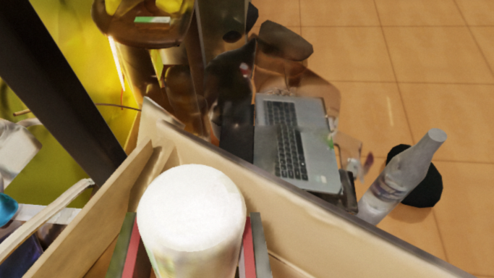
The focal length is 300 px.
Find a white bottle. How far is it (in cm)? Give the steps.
Location: (210, 221)
Edge pixels: (141, 238), (241, 238)
Apparent span = 241 − 141 = 100 px
Real span ≈ 2.9 cm
Depth = focal length × real span ÷ apparent span = 300 × 2.9 ÷ 100 = 8.7 cm
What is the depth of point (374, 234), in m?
0.088
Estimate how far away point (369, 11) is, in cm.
157.9
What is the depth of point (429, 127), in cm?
116.3
